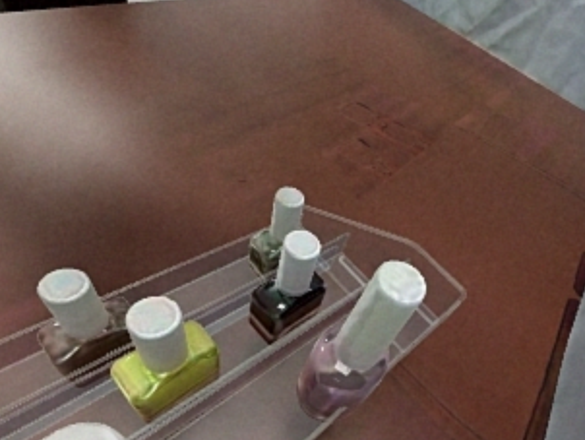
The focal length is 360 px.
Q1. What distance is pixel (423,408) from the camera at?
A1. about 0.203 m

Q2. What's the depth to the mauve nail polish bottle at (349,386)?
A2. about 0.116 m

Q3. Depth to pixel (473,408), please.
A3. about 0.205 m

Q4. For this image, is the camera closer to pixel (529,342) or not, when compared with pixel (214,345)? Answer yes or no.
A4. no

Q5. Next: pixel (53,336) or pixel (452,146), which is closer to the camera?
A5. pixel (53,336)

Q6. In the actual world, the mauve nail polish bottle at (349,386) is how far from pixel (452,146)?
A6. about 0.395 m

